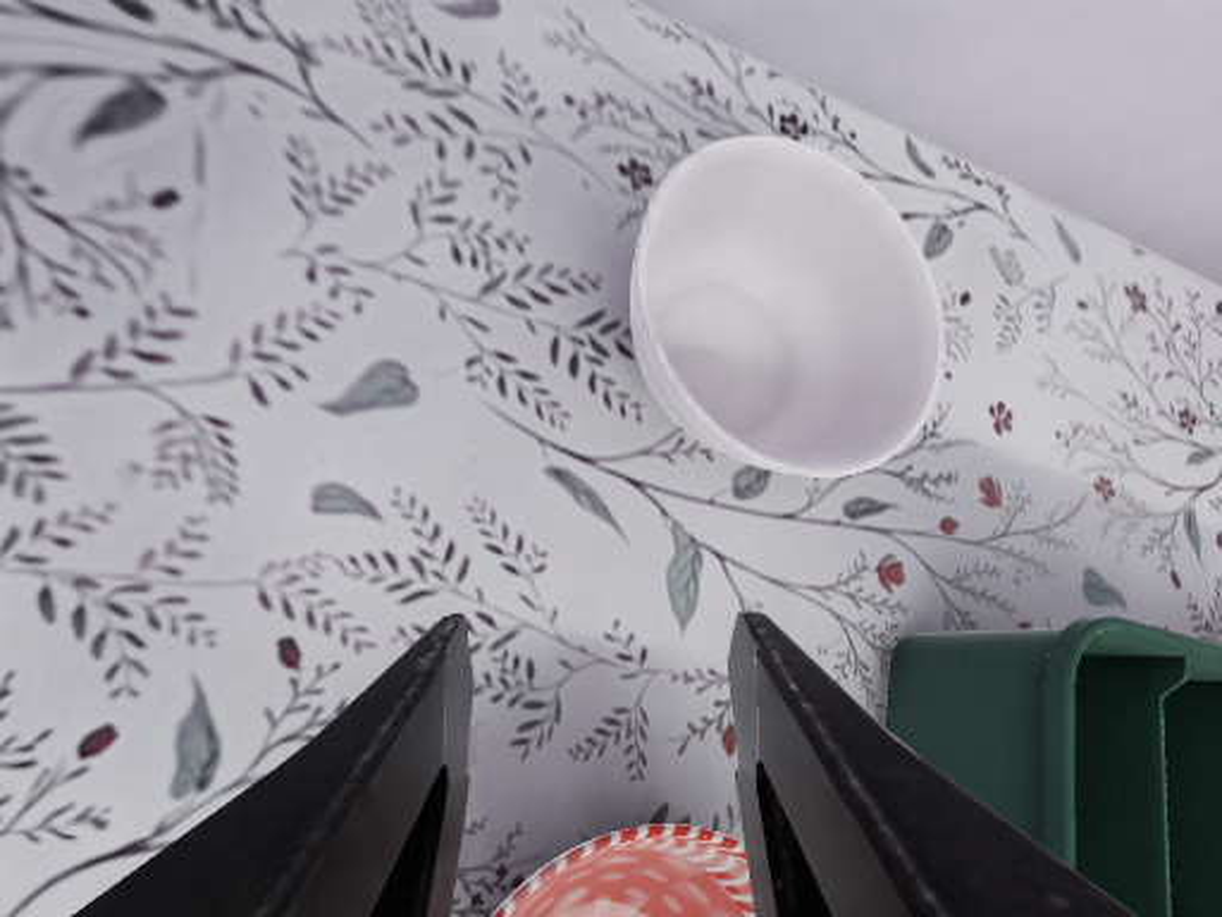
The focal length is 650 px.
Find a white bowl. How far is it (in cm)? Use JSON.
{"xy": [781, 268], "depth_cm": 26.5}
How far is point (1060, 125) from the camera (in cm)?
32.5
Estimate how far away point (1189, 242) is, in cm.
38.9
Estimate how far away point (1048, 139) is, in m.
0.334
